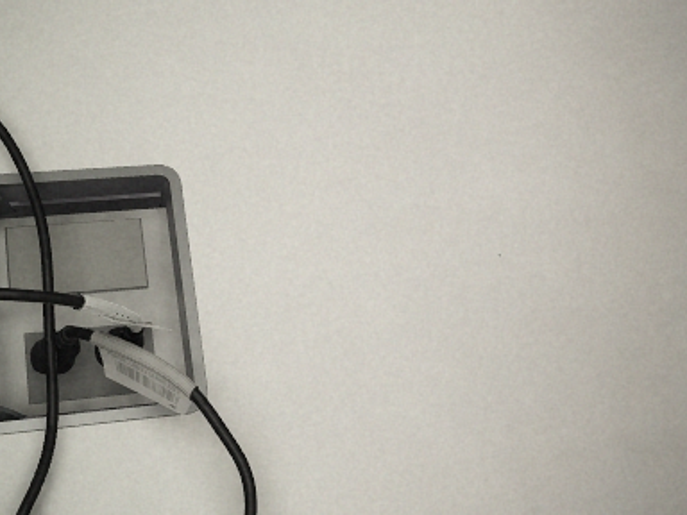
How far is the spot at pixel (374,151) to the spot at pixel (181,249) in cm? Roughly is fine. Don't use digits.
fourteen centimetres

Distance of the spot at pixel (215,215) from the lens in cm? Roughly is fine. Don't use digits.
seventy centimetres

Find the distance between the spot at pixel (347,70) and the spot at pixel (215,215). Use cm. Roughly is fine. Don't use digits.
fourteen centimetres

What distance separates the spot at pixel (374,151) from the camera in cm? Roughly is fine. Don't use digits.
seventy-four centimetres

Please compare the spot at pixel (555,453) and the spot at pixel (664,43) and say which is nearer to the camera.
the spot at pixel (555,453)

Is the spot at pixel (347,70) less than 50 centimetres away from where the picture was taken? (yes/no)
no

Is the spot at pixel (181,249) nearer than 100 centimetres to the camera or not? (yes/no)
yes

